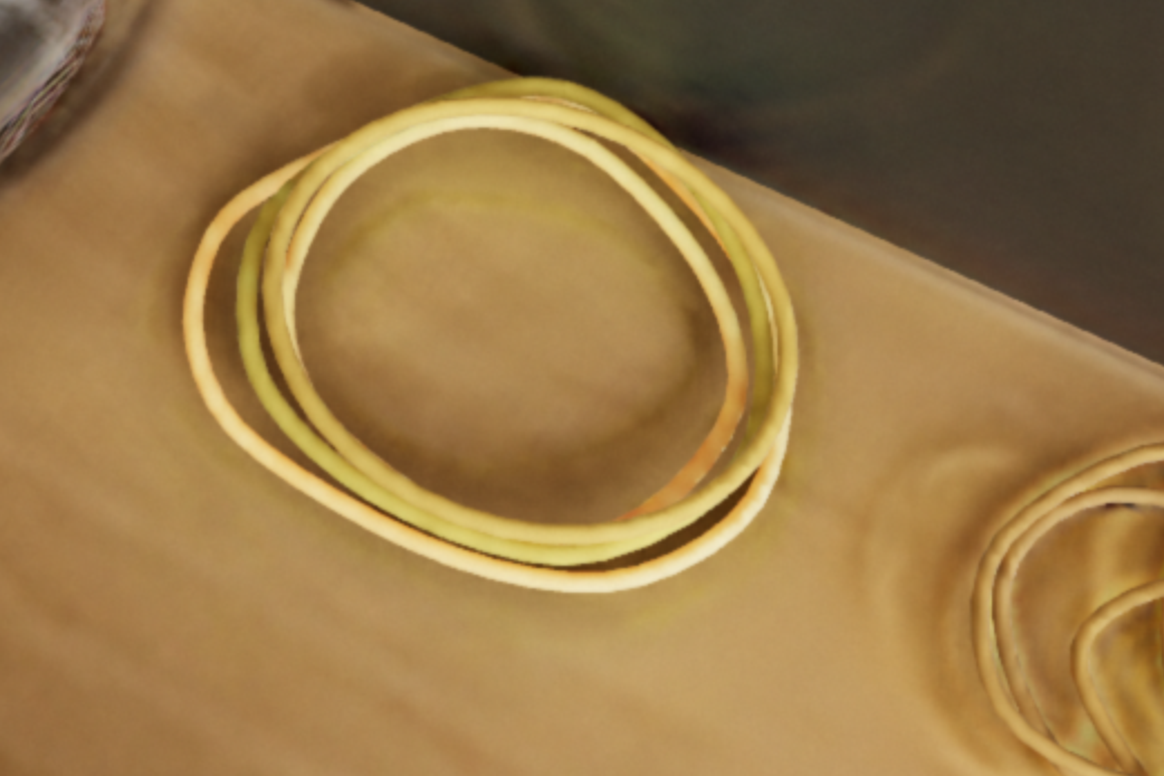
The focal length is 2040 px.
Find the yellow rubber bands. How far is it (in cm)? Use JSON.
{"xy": [271, 303], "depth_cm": 20.6}
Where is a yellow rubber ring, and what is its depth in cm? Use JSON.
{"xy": [575, 144], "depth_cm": 22.2}
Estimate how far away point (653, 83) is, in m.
0.220
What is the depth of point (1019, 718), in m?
0.192
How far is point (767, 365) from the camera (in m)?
0.208
